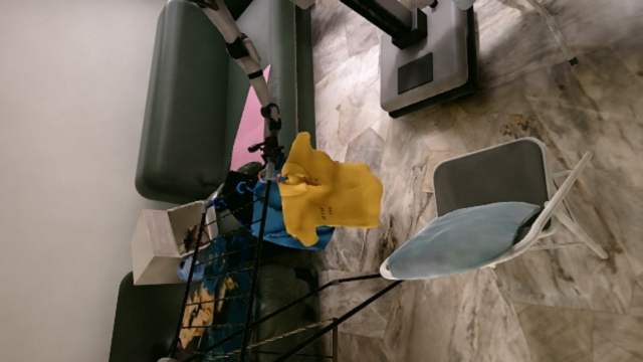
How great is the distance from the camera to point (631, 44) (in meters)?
1.30

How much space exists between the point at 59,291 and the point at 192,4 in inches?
86.66

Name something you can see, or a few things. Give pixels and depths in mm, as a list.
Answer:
- light blue cushion [476, 242]: 778 mm
- black drying rack [245, 332]: 1133 mm
- grey folding chair [454, 177]: 1251 mm
- yellow cloth [334, 191]: 1682 mm

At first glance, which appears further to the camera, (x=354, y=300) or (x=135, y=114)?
(x=135, y=114)

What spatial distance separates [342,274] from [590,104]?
56.71 inches

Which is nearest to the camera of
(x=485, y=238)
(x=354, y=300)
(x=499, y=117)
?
(x=485, y=238)

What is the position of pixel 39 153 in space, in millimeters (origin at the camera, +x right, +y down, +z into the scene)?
(-1804, -177, 2364)

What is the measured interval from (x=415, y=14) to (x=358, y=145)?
80.4 centimetres

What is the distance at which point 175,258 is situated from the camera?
75.69 inches

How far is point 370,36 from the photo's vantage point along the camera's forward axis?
238.9cm

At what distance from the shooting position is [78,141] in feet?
8.31

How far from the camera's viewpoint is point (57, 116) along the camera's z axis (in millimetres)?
2491

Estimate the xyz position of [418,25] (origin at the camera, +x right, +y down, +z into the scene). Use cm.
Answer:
(45.4, -72.6, 172.8)

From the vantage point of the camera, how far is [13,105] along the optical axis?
2.35 m

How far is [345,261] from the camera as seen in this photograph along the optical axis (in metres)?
2.16

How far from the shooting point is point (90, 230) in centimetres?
243.0

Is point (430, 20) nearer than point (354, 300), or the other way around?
point (430, 20)

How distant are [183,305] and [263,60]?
5.285 ft
